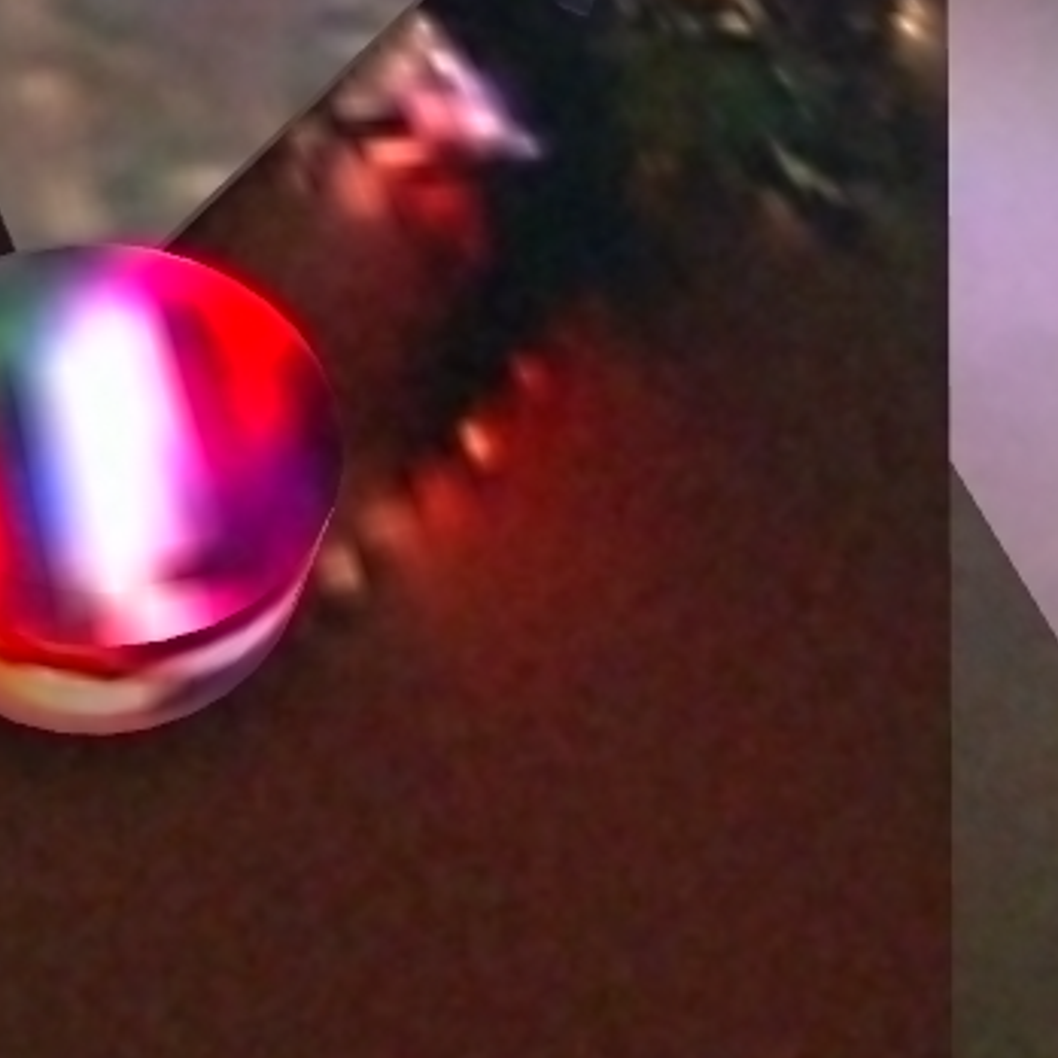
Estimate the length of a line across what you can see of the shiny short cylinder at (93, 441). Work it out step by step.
Real size ~ 4.7 cm
Opposite edges: (29, 249), (185, 715)
Size in pixels = sqrt((185 - 29)**2 + (715 - 249)**2) = 491 px
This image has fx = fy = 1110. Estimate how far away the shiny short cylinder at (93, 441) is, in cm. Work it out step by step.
Distance from the camera = focal length * real size / size in pixels = 1110 * 4.7 / 491 = 10.6 cm
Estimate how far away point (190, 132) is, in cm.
15.4
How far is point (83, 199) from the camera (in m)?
0.144
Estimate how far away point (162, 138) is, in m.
0.153
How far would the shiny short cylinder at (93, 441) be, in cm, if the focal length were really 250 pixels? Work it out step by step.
Distance from the camera = focal length * real size / size in pixels = 250 * 4.7 / 491 = 2.4 cm
